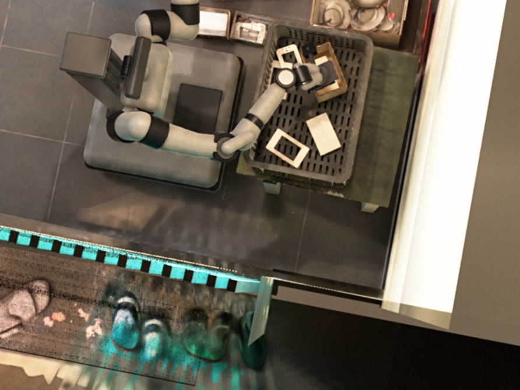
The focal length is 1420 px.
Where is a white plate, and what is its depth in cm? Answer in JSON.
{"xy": [323, 128], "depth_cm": 453.7}
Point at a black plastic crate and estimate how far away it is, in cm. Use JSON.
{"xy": [337, 38], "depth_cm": 446.8}
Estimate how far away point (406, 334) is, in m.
4.976
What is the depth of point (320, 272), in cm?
503.9
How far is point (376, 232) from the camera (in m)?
5.054
